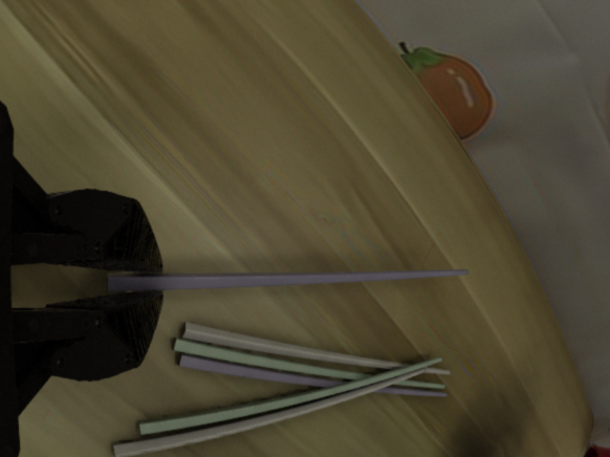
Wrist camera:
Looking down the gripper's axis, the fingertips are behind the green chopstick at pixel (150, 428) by 0.024 m.
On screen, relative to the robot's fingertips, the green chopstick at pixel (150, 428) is lower.
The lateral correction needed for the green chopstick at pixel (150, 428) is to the left.
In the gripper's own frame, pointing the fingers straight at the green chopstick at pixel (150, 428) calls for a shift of 0.018 m to the left and 0.089 m down.
